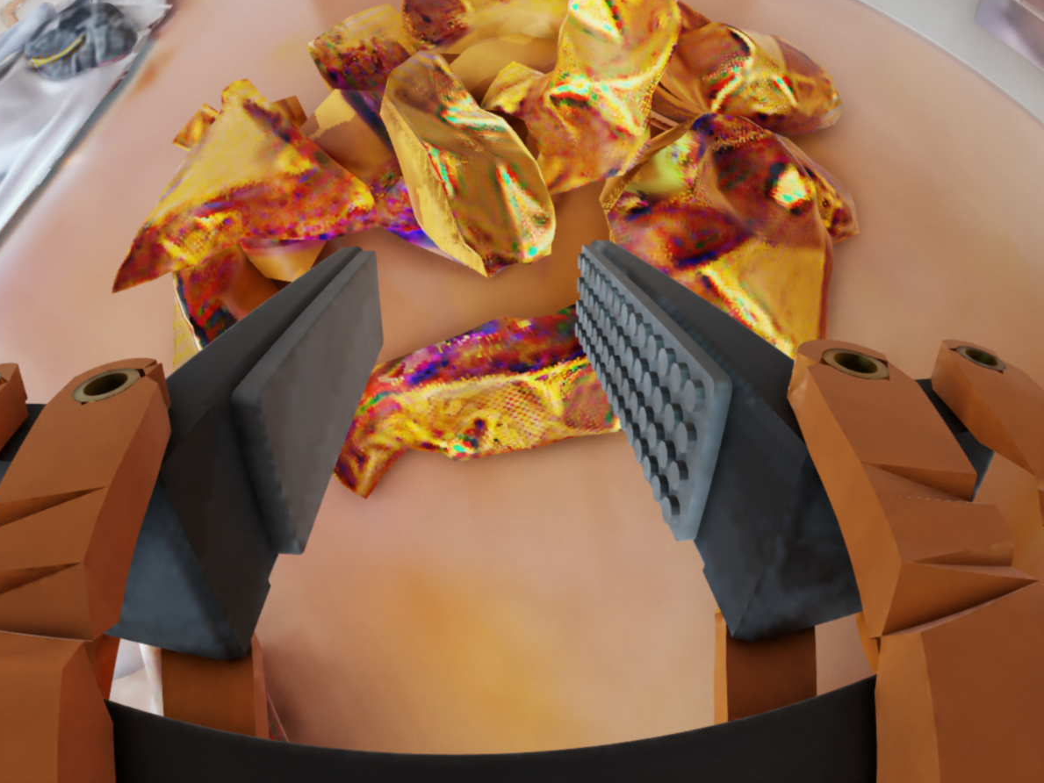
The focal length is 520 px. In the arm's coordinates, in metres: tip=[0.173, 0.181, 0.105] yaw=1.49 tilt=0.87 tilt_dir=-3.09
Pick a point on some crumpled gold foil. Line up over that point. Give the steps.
Crumpled gold foil: at (486, 166)
Going straight down, the gripper lands at: (501, 366)
Gap right in the picture ~ 0.002 m
Gap up in the picture ~ 0.048 m
Picture right, in the arm's axes = (cos(yaw), sin(yaw)) = (cos(1.49), sin(1.49)) = (0.081, 0.997)
Picture up, in the arm's axes = (-sin(yaw), cos(yaw)) = (-0.997, 0.081)
Move = gap right * picture right + gap up * picture up = 0.002 * (0.081, 0.997) + 0.048 * (-0.997, 0.081) = (-0.048, 0.006) m
New position = tip + move = (0.173, 0.181) + (-0.048, 0.006) = (0.125, 0.187) m
Length of the move = sqrt((-0.048)**2 + 0.006**2) = 0.048 m
Lined up before moving (within 0.02 m)? 0.048 >= 0.02, so no
